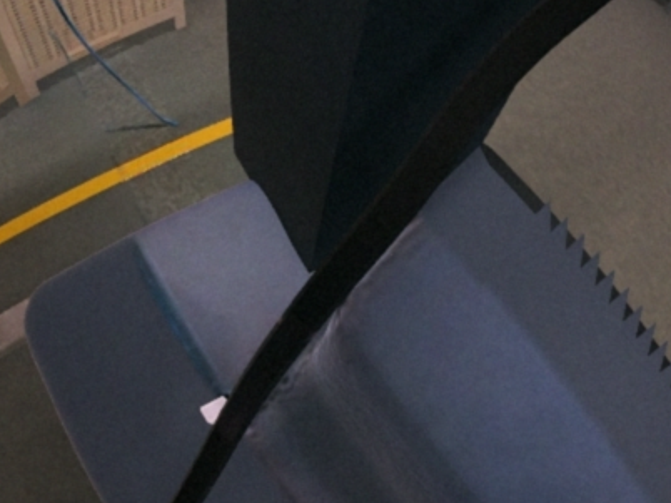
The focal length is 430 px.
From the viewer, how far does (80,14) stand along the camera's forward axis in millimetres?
822

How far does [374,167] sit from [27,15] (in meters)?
1.010

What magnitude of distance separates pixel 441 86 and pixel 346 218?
4.28 inches

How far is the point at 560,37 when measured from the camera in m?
0.120

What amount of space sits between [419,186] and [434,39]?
75mm

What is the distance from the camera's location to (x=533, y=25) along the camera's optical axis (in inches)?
4.71

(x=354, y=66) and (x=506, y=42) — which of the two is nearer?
(x=506, y=42)

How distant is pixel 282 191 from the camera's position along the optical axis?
302 mm

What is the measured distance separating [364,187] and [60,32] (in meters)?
1.028

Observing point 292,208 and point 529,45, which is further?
point 292,208

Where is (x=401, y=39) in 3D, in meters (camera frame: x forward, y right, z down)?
(0.157, 0.027, -0.085)

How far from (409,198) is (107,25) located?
3.723 ft

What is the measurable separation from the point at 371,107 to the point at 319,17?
0.156ft

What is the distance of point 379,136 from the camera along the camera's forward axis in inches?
8.42

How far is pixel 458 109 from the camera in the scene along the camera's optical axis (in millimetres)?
137

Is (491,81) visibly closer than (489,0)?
Yes

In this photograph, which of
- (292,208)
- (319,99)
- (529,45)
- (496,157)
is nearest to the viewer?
(529,45)

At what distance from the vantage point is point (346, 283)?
0.155 meters

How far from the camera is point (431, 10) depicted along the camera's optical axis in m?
0.150

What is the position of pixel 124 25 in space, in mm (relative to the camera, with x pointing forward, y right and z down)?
(944, -564, -599)

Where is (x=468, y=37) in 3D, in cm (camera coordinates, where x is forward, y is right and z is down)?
(17.9, 6.4, -9.9)

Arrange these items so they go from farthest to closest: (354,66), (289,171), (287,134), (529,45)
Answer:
1. (289,171)
2. (287,134)
3. (354,66)
4. (529,45)

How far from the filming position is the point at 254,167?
0.343m
